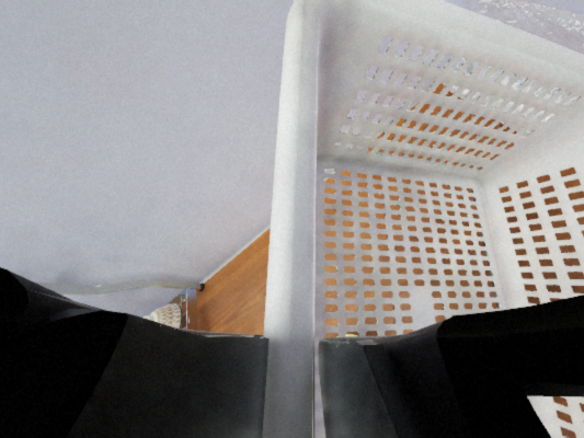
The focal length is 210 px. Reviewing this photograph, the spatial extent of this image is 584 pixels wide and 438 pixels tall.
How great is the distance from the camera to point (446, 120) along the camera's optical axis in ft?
0.512

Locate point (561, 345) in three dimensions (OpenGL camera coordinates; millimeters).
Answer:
(23, -11, -16)

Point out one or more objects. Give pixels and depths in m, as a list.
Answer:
- white plastic basket [295, 294]: 0.054 m

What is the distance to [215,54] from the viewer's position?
30.4 cm

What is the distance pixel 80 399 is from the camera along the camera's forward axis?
14 mm

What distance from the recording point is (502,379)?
1.1 centimetres

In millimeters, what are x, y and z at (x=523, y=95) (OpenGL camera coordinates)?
(166, 88, -137)

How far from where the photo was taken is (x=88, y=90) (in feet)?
0.982

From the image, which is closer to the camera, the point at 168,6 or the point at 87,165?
the point at 168,6

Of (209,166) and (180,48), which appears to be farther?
(209,166)

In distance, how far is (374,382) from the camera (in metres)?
0.018

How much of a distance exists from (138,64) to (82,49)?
0.052 meters

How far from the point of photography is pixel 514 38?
113 mm

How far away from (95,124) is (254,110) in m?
0.228

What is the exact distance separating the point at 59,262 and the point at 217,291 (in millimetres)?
333

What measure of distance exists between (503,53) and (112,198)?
0.548m

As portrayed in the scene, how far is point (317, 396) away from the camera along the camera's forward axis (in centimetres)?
13.9

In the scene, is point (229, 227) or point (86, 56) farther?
point (229, 227)
